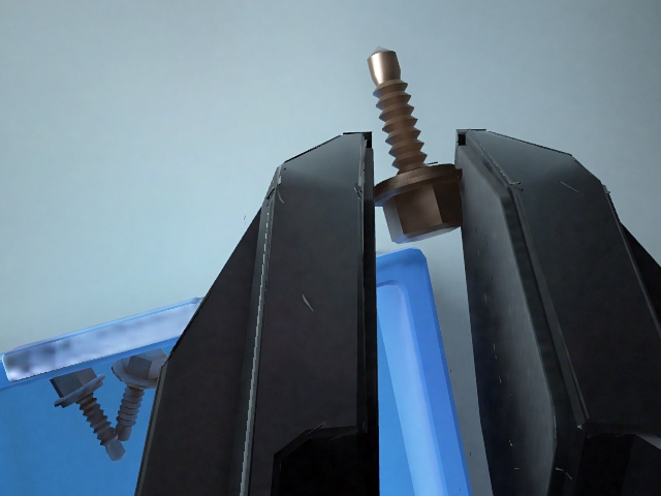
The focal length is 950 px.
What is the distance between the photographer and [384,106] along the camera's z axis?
0.102 metres

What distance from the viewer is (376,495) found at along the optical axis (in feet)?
0.202

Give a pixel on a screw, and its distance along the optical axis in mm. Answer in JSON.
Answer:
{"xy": [423, 208], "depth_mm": 98}

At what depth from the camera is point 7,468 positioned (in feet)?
0.616

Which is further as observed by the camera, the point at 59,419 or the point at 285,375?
the point at 59,419

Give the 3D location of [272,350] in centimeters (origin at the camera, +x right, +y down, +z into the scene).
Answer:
(-0.4, 0.7, 6.2)

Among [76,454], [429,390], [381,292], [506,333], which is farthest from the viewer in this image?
[76,454]

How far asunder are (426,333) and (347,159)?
5.3 centimetres

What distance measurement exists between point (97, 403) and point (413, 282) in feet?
0.263

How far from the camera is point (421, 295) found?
13.6cm

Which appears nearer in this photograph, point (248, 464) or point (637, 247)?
point (248, 464)

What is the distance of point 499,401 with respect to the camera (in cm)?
8.0

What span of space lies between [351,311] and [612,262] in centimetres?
1.9

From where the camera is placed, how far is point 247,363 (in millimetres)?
69

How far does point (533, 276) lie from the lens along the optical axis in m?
0.068

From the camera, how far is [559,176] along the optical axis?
0.257ft

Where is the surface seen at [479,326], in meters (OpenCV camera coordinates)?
(0.014, 0.007, 0.090)

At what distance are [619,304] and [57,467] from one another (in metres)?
0.154
